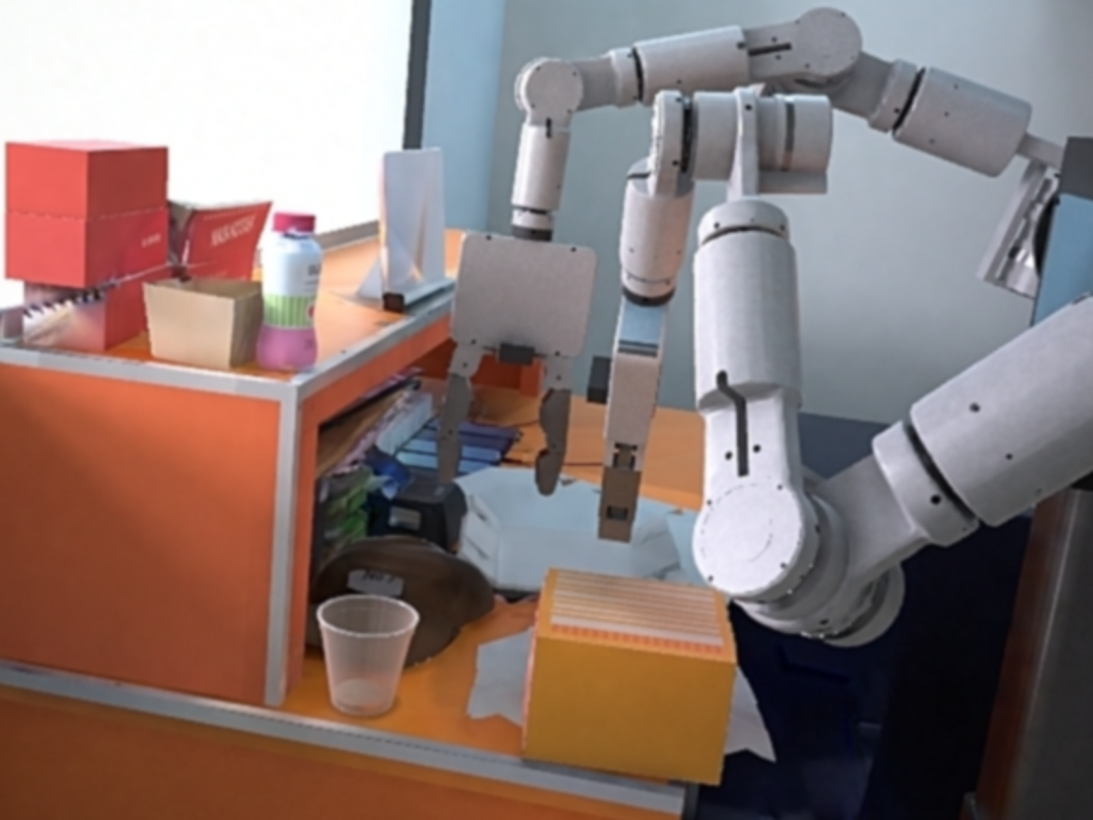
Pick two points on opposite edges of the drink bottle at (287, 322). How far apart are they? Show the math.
True size: about 12.2 cm
Opposite edges: (285, 371), (293, 234)
Size in the image = sqrt((293 - 285)^2 + (371 - 234)^2) = 137 px
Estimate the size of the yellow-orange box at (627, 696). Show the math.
True size: about 17.2 cm
Opposite edges: (530, 684), (730, 710)
Size in the image = sqrt((730 - 530)^2 + (710 - 684)^2) = 202 px
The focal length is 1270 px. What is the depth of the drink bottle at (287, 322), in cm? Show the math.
Distance from the camera = focal length * true size / size in the image = 1270 * 12.2 / 137 = 113.1 cm
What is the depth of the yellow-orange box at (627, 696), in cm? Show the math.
Distance from the camera = focal length * true size / size in the image = 1270 * 17.2 / 202 = 108.1 cm
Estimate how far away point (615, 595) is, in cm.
119.7
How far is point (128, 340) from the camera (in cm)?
122.4
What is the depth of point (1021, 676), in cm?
119.3
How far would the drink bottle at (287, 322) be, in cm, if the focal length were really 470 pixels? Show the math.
Distance from the camera = focal length * true size / size in the image = 470 * 12.2 / 137 = 41.9 cm
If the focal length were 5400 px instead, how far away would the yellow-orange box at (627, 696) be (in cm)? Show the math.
Distance from the camera = focal length * true size / size in the image = 5400 * 17.2 / 202 = 459.8 cm
